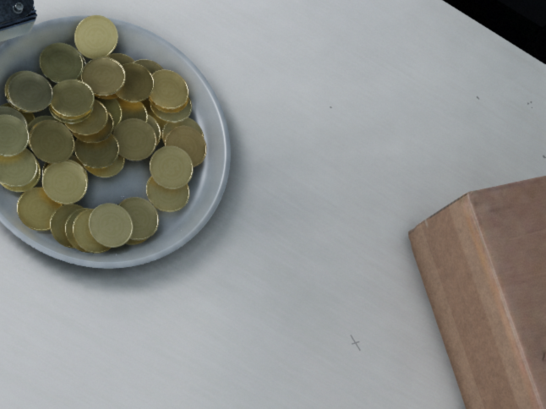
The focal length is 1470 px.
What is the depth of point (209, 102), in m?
1.125
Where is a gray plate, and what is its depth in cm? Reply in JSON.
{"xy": [131, 43], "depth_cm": 113.2}
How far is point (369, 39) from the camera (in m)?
1.207
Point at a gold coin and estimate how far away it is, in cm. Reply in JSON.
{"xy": [113, 221], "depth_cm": 107.1}
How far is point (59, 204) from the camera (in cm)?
107.0
